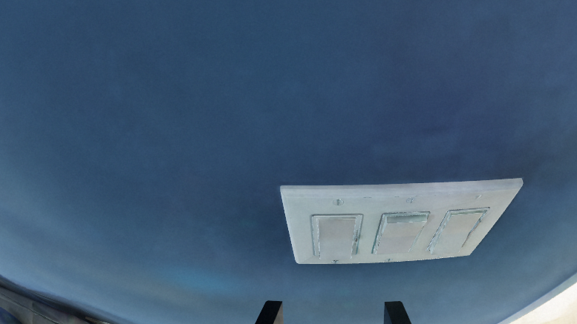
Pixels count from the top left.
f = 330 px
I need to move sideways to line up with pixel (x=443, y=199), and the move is 3 inches to the right.
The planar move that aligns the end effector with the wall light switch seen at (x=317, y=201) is 0 inches to the left and 2 inches up.
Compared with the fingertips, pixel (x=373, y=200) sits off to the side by 1 inch to the right.
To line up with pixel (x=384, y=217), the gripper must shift right.
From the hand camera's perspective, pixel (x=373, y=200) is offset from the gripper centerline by 2 inches up.
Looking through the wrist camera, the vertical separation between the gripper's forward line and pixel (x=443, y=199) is 2 inches up.
